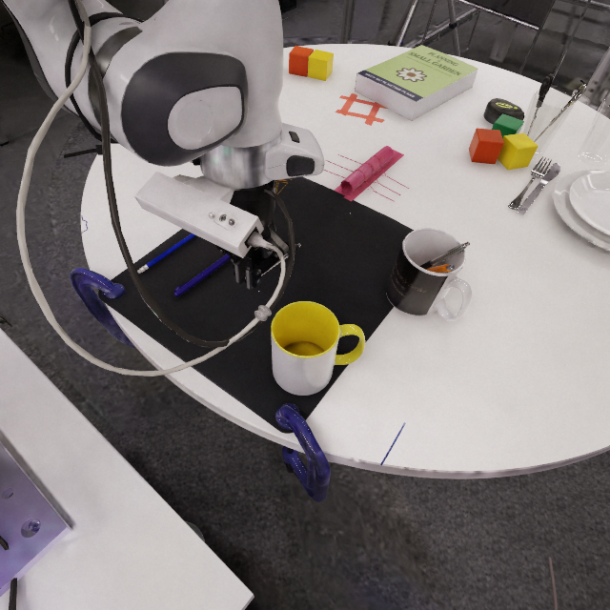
the red cube near (484, 146) depth:
35.3 in
the green book near (418, 85) depth:
40.7 in
the blue curved rod near (313, 477) depth:
22.7 in
grip width for the red cube near (484, 146):
2.7 in
